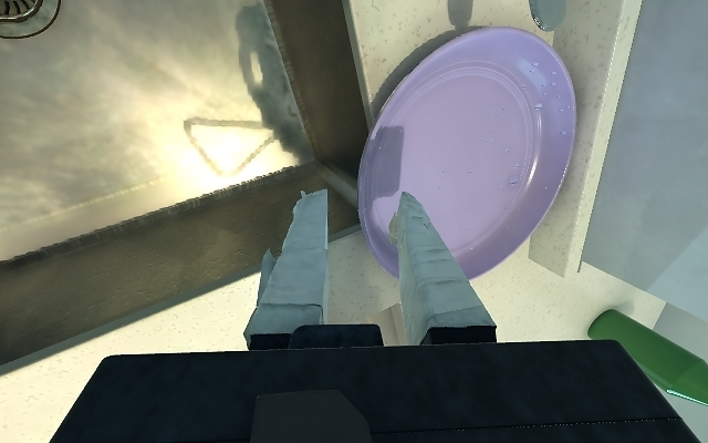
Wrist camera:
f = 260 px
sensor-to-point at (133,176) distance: 322 millimetres
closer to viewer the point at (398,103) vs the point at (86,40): The point at (398,103)
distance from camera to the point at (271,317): 70 millimetres
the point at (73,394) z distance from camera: 189 millimetres
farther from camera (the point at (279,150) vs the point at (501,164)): The point at (279,150)
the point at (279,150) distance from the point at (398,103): 235 millimetres
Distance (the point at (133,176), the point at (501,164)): 419 millimetres
